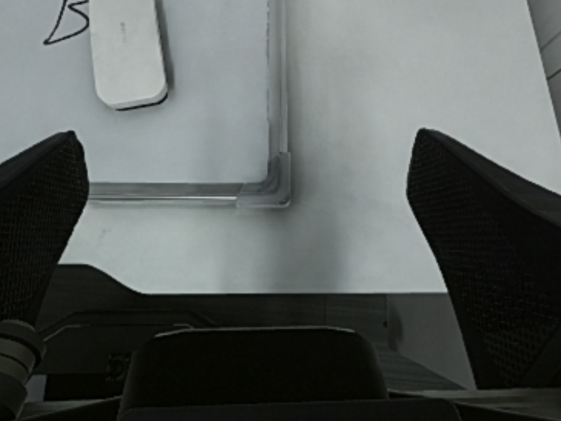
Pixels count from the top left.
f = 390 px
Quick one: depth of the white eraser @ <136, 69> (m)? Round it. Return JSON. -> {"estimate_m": 0.32}
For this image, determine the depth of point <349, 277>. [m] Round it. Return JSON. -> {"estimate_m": 0.35}
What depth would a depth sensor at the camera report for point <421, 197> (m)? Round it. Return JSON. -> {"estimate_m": 0.12}
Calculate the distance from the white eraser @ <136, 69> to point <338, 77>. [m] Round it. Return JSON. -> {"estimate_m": 0.19}
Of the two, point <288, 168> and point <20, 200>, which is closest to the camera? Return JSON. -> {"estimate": "point <20, 200>"}
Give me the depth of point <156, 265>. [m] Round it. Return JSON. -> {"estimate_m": 0.34}
